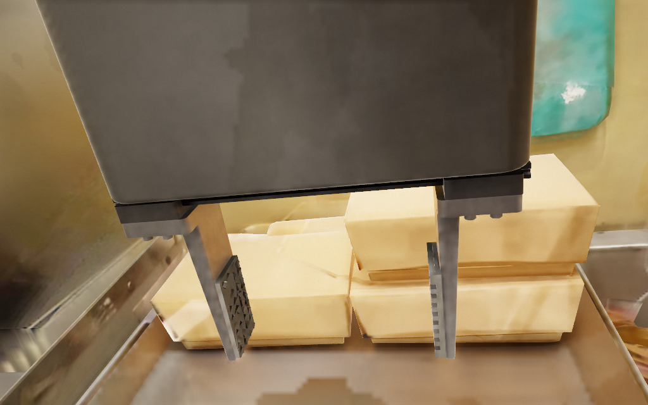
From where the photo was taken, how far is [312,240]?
0.399m

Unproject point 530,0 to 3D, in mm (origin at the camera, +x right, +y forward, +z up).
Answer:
(54, 124, 53)

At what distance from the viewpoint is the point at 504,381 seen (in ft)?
0.971

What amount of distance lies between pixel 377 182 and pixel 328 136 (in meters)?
0.021

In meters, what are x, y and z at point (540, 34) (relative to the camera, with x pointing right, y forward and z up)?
(0.173, 0.382, 0.134)

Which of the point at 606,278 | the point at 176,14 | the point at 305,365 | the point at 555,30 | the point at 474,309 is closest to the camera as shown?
the point at 176,14

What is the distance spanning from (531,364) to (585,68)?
0.789 feet

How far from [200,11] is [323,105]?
0.043 meters

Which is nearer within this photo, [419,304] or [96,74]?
[96,74]

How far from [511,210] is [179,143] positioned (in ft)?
0.351

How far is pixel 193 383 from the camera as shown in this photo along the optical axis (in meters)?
0.337

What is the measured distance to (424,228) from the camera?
0.287 m

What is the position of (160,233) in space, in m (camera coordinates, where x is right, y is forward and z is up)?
(-0.059, 0.172, -0.011)

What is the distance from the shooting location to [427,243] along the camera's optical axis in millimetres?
191

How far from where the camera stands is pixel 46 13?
141mm

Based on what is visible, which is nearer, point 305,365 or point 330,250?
point 305,365

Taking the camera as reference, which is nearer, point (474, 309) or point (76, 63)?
point (76, 63)

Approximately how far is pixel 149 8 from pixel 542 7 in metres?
0.339

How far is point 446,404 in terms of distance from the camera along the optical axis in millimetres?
287

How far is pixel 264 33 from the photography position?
134 millimetres

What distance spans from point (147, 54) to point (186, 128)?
2.4 cm

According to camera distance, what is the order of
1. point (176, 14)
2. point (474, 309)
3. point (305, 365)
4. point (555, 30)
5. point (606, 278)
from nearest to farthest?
point (176, 14) < point (474, 309) < point (305, 365) < point (555, 30) < point (606, 278)

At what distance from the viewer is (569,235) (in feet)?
0.899
